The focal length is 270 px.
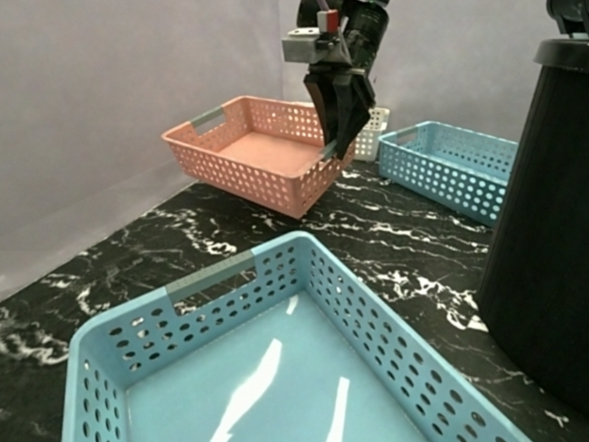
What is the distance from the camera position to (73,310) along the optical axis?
1.157 ft

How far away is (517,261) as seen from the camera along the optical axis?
0.23 meters

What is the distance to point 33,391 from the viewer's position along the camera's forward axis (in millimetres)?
288

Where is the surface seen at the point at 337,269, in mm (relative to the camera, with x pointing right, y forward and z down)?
(46, 269, 42)

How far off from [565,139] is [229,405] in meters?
0.33

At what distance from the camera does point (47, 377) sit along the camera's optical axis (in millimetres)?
296

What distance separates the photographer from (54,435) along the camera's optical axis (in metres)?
0.26

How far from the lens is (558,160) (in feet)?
0.56

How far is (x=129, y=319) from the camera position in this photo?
0.813 ft

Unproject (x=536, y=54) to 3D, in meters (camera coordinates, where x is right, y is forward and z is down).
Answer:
(0.193, 0.180, -0.132)

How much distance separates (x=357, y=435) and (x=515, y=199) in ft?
0.77

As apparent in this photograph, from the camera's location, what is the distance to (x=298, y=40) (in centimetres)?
26.3

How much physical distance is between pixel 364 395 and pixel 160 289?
0.20 m

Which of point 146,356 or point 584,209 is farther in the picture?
point 146,356

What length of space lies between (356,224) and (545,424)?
29.0 cm

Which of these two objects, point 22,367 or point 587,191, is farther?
point 22,367

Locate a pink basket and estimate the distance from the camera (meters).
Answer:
[244,171], 0.392 meters

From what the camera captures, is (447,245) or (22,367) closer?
(22,367)
